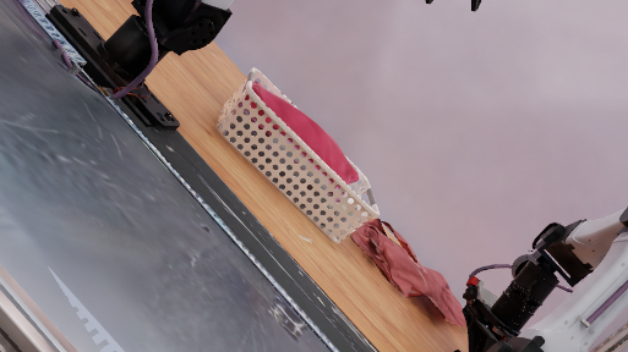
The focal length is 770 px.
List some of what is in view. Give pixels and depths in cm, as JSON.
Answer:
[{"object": "dusty red cloth", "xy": [409, 282], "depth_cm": 131.4}, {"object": "white plastic basket", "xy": [220, 130], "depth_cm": 114.8}]

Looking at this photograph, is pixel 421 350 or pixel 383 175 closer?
pixel 421 350

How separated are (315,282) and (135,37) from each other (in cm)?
37.9

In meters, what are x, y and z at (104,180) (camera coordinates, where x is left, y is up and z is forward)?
(0.193, -0.004, 0.706)

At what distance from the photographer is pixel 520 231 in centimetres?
165.5

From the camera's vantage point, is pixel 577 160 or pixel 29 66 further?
pixel 577 160

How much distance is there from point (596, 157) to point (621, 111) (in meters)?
0.10

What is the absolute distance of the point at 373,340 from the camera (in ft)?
3.29

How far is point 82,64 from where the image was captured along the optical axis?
905 millimetres

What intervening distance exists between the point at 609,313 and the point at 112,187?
59.8 cm

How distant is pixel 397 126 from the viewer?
1685mm

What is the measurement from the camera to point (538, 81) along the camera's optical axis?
162.5cm

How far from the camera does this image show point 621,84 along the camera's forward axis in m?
1.60

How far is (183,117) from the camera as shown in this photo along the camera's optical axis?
3.508 ft

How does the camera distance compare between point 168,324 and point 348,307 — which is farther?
point 348,307

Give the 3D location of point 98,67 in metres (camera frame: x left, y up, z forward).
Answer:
(0.256, 0.129, 0.915)

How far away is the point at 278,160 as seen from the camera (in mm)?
1158

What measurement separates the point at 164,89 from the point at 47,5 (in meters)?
0.21
